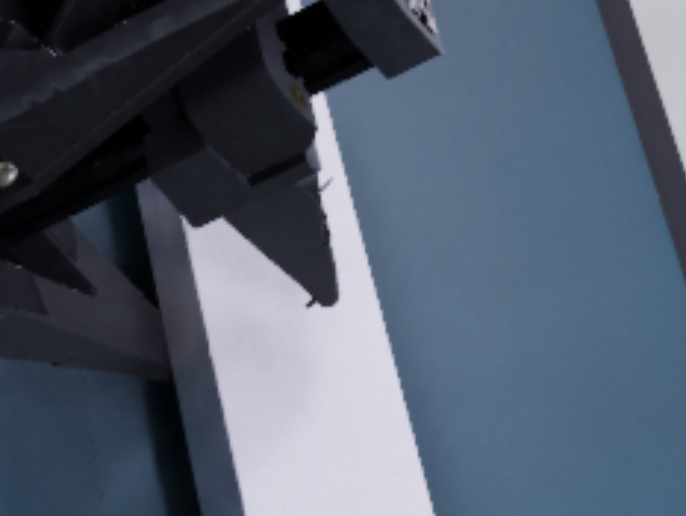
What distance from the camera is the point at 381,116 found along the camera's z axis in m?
0.514

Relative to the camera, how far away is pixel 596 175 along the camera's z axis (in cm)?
51.8

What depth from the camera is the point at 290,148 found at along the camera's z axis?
1.187 feet

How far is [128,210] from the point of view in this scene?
48.4 cm

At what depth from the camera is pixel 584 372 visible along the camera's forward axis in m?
0.486

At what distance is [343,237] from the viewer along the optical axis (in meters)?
0.472

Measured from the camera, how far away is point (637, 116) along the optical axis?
531 millimetres

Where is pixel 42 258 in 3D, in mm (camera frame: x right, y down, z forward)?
(-59, 0, 433)

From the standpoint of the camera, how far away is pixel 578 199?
51.3cm

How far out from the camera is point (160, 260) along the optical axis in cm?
45.6

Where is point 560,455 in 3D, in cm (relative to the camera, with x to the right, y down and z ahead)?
(4.6, 4.2, 47.3)
